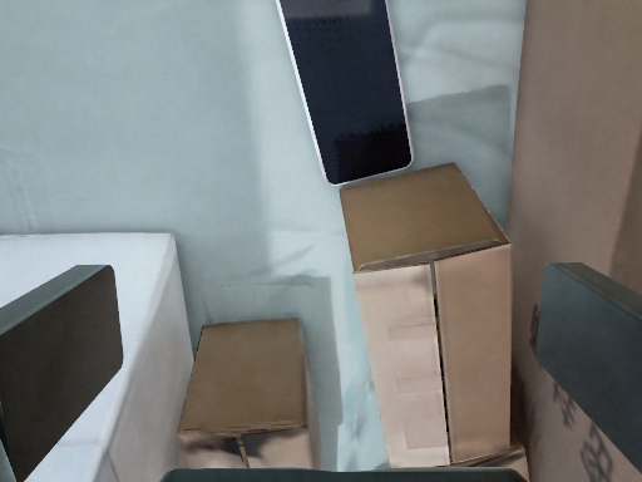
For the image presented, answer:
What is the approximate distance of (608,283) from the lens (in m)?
0.086

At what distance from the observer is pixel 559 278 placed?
0.094m

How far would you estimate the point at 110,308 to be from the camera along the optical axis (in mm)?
98

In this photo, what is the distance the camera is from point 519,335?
1.543ft

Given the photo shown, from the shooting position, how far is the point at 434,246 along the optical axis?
0.345 m

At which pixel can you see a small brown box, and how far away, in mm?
(240, 360), 475 mm

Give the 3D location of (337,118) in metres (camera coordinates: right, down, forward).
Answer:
(0.014, -0.099, 0.410)

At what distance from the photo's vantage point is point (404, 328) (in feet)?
1.159

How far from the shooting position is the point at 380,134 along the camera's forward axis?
0.418m

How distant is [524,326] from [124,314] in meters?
0.339

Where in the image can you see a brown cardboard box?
(463, 411)

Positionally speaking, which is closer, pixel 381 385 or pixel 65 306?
pixel 65 306

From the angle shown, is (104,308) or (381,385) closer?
(104,308)

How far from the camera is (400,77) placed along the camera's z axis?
0.395 m

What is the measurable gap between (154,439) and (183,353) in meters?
0.115

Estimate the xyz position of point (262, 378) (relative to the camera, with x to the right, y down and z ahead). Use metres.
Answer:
(-0.053, 0.124, 0.457)

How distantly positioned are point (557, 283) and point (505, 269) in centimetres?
25.5

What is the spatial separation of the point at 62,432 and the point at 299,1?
0.351 meters

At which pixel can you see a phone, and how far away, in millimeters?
(359, 88), 397 millimeters

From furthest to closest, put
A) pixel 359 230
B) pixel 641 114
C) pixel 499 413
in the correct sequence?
pixel 499 413, pixel 359 230, pixel 641 114
